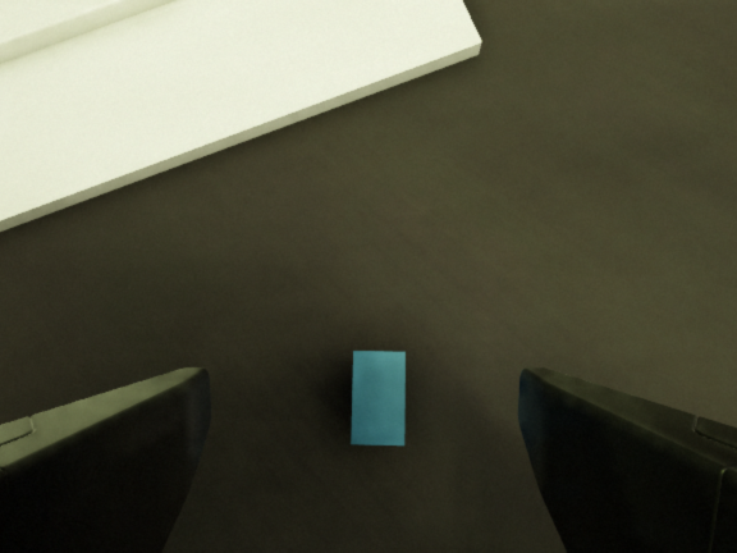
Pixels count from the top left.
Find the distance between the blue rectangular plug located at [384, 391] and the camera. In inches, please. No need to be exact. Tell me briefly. It's 5 inches away.
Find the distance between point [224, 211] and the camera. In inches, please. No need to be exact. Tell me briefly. It's 7 inches away.
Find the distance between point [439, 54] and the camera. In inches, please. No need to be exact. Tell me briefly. It's 7 inches away.
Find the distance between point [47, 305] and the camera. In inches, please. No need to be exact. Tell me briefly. It's 7 inches away.
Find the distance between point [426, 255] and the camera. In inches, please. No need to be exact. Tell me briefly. It's 6 inches away.
